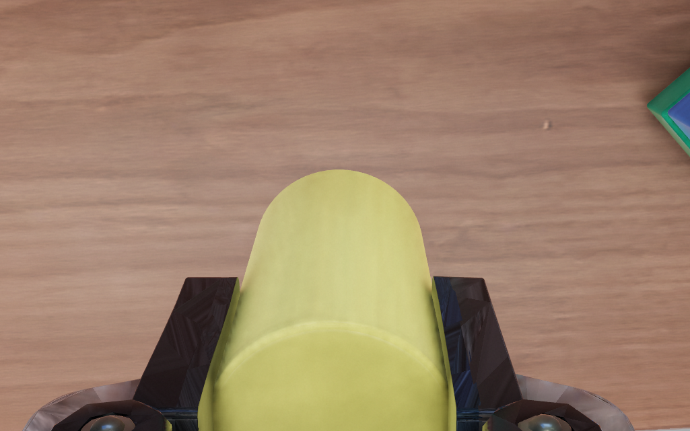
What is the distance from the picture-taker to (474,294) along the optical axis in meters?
0.12

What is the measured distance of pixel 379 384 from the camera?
104 mm

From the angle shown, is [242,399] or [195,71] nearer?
[242,399]

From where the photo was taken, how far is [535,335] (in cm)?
28.4

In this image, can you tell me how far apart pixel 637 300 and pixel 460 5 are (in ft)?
0.35

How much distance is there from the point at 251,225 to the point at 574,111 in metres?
0.10

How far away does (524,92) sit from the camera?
0.855 feet

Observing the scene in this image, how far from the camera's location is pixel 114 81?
0.856 ft

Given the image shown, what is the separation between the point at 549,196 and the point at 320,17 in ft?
0.28

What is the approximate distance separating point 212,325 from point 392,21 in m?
0.16

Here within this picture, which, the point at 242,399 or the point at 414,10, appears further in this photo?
the point at 414,10

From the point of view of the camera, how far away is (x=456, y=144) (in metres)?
0.27

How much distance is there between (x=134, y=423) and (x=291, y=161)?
0.604 feet

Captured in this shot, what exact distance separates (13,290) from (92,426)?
0.21 metres

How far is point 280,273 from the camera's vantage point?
0.388 feet

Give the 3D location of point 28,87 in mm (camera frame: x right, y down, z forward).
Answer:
(-91, -37, 261)

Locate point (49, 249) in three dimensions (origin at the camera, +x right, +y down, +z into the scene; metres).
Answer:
(-0.090, 0.010, 0.277)

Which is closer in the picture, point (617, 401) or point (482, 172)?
point (482, 172)

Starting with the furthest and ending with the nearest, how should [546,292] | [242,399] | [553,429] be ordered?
[546,292], [242,399], [553,429]

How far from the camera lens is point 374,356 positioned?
102mm

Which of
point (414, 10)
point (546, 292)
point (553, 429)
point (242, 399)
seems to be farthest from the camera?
point (546, 292)

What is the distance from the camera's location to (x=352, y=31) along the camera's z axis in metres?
0.26

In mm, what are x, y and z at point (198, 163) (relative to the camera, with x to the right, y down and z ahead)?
(-43, -15, 268)
